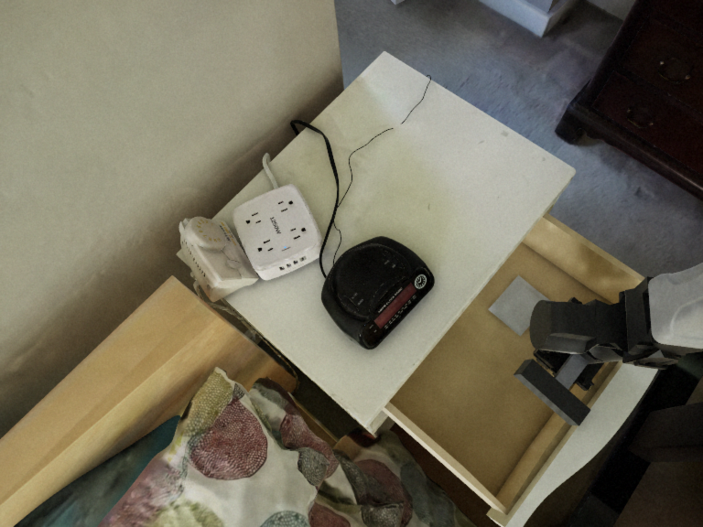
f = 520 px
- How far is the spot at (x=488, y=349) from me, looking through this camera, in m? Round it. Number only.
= 0.84
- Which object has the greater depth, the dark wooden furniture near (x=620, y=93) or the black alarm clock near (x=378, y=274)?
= dark wooden furniture
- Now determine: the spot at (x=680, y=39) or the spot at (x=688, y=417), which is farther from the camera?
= spot at (x=680, y=39)
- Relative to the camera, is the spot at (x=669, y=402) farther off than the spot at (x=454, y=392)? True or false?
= True
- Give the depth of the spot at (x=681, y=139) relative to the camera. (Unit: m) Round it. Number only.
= 1.27
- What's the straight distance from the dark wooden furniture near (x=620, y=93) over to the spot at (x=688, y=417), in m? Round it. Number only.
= 0.79
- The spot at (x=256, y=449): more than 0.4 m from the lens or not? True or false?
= True
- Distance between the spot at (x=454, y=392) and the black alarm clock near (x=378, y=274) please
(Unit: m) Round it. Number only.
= 0.28
